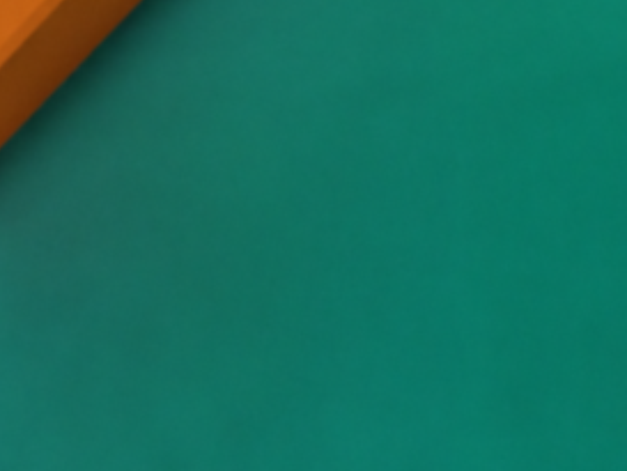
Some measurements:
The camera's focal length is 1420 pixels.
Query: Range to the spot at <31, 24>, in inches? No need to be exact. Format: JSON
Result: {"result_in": 7}
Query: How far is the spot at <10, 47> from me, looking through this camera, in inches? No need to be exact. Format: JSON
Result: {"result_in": 7}
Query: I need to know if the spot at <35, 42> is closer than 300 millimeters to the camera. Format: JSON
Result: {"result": true}
